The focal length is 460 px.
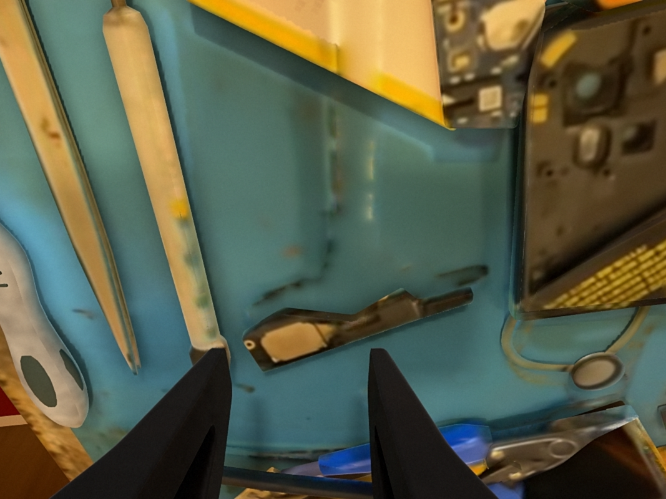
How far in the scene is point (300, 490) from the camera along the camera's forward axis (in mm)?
165

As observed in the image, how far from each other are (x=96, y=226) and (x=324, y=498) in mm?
128

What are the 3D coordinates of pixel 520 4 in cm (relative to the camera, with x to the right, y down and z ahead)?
(3.5, -4.5, 8.6)

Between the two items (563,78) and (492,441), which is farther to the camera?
(492,441)

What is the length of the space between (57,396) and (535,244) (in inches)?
5.78

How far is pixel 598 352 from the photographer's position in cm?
14.5

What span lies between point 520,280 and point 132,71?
10.4 centimetres

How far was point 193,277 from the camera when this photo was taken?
0.119m

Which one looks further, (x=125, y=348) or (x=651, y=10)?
(x=125, y=348)

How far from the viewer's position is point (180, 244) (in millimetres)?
113

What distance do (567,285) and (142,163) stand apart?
110 millimetres

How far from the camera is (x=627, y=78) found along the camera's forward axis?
96 mm

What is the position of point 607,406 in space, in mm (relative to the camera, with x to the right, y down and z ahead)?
(93, 53, 158)

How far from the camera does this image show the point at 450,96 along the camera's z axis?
0.095m

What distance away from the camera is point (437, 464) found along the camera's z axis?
6.0 centimetres

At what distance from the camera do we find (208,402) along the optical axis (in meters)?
0.082

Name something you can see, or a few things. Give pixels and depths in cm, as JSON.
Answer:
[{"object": "small oval disc", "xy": [592, 365], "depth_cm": 14.4}, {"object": "electronic component", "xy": [274, 341], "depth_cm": 13.8}, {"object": "white toothbrush", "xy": [4, 279], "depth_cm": 12.1}, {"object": "blue handled pliers", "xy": [504, 464], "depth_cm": 15.7}]

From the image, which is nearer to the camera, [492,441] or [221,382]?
[221,382]
